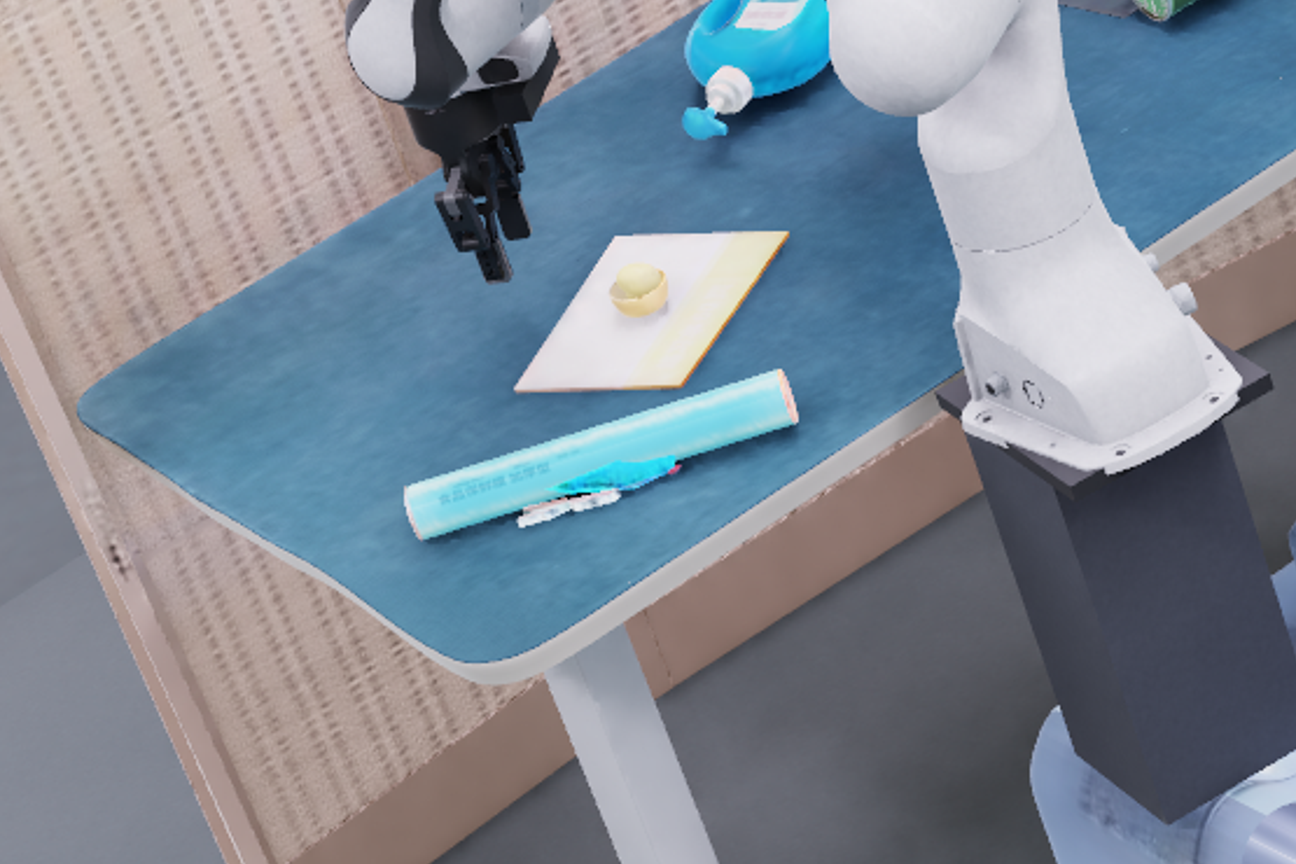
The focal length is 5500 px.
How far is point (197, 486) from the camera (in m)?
4.311
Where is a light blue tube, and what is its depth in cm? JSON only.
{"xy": [563, 472], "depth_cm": 408.8}
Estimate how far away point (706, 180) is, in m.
4.447
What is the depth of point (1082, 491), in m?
3.881
